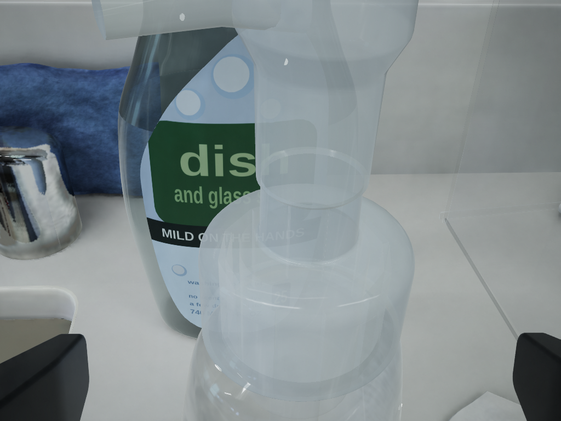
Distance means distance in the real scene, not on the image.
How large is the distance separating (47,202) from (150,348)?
87 mm

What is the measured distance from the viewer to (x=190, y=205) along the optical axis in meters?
0.22

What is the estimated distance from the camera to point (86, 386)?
4.28 inches

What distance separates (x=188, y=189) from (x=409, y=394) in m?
0.12

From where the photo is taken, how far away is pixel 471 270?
0.31 metres

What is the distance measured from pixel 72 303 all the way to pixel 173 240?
0.09m

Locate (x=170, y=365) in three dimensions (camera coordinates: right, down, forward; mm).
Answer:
(-45, 64, 259)

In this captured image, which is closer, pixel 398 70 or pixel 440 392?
pixel 440 392

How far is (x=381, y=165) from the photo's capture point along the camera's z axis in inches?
14.49

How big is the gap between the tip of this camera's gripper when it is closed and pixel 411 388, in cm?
15.7

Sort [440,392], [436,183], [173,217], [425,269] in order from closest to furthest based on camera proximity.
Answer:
[173,217]
[440,392]
[425,269]
[436,183]

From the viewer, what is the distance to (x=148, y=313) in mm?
282

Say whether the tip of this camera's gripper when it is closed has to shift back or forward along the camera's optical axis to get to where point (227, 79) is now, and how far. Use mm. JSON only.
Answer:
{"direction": "forward", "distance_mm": 81}

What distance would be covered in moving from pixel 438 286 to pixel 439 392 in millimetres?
61

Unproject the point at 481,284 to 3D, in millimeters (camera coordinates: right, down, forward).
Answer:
(96, 35, 301)

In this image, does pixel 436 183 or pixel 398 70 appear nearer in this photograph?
pixel 398 70

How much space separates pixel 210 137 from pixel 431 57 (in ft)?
0.56

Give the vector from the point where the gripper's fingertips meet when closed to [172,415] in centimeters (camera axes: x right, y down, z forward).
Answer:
(-4.5, 5.1, 13.0)

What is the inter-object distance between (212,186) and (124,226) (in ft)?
0.43

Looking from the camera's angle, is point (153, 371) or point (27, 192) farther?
point (27, 192)

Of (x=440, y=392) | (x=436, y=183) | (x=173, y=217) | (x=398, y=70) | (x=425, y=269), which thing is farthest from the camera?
(x=436, y=183)

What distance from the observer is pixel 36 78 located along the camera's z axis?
302mm

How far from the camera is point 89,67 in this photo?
0.32 meters

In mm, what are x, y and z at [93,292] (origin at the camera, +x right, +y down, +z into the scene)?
(-86, 38, 291)

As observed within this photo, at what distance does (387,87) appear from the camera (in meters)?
0.34

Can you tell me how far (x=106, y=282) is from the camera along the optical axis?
0.973 feet

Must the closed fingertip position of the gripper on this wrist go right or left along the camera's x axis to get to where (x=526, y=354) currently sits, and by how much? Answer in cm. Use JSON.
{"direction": "right", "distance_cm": 3.7}
